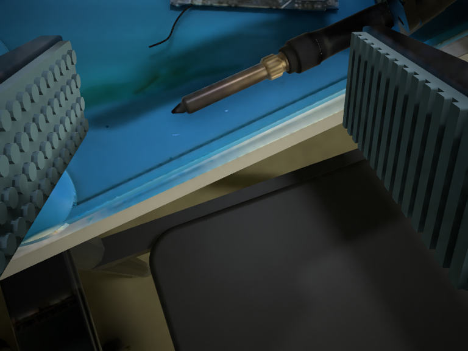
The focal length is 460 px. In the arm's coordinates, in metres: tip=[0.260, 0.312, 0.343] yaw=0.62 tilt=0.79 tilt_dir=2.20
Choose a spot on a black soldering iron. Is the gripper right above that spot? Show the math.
Black soldering iron: pixel (316, 48)
Spot straight below the gripper: (225, 264)
Gap right in the picture: about 0.047 m
Gap up in the picture: about 0.065 m
Picture right, in the arm's axes = (cos(yaw), sin(yaw)) = (cos(0.62), sin(0.62)) = (0.814, 0.581)
Picture up, in the arm's axes = (-sin(yaw), cos(yaw)) = (-0.581, 0.814)
Move = gap right * picture right + gap up * picture up = 0.047 * (0.814, 0.581) + 0.065 * (-0.581, 0.814) = (0.000, 0.080) m
Target = tip + move = (0.260, 0.312) + (0.000, 0.080) = (0.260, 0.392) m
Distance to move = sqrt(0.000^2 + 0.080^2) = 0.080 m
Lined up (within 0.02 m)? 0.080 >= 0.02, so no
